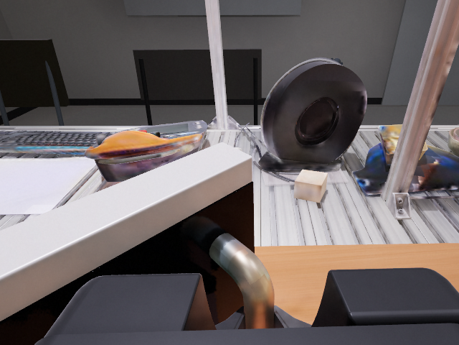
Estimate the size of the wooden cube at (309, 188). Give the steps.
Actual size ≈ 5.8 cm
Edges: (308, 200), (312, 171)
Size in the image = √((312 − 308)² + (200 − 171)²) = 29 px
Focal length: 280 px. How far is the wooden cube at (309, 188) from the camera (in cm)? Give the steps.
Depth = focal length × actual size ÷ size in the image = 280 × 5.8 ÷ 29 = 56.0 cm
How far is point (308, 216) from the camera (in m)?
0.498
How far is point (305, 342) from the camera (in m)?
0.035
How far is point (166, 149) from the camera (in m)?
0.532
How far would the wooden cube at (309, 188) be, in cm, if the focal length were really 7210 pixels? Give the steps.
Depth = focal length × actual size ÷ size in the image = 7210 × 5.8 ÷ 29 = 1442.0 cm
